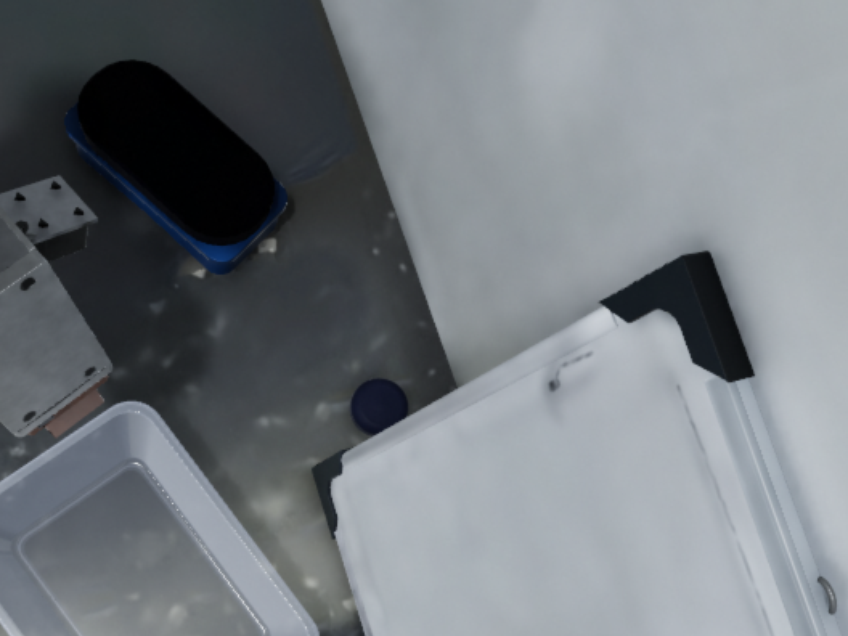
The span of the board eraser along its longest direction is 12 centimeters.
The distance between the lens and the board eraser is 54 centimeters.
